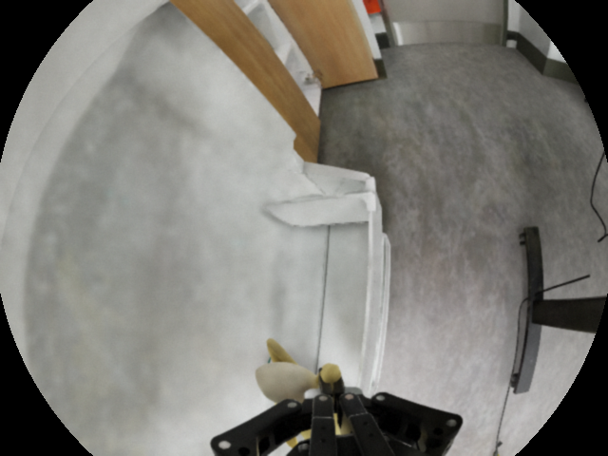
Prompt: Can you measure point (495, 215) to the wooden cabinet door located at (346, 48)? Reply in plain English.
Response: Straight line: 108.7 cm.

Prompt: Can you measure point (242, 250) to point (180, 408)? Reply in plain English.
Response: Straight line: 21.0 cm.

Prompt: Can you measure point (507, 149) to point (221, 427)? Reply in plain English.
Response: Straight line: 130.0 cm.

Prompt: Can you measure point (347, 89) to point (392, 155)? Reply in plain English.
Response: Straight line: 61.9 cm.

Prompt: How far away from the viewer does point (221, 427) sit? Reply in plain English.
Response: 18.0 cm, roughly.

